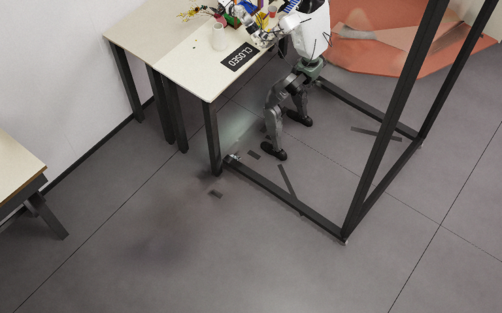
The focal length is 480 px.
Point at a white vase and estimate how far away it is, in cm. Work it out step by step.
Pixel: (221, 42)
Edge pixels: (219, 22), (219, 51)
Span in the image = 51 - 22 = 29 px
Physical span ≈ 14.8 cm
Depth = focal length * physical span / span in the image = 480 * 14.8 / 29 = 245.0 cm
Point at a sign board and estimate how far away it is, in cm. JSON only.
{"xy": [235, 61], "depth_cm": 250.1}
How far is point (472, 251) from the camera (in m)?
2.755
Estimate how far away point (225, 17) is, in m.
2.642
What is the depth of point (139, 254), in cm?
274.2
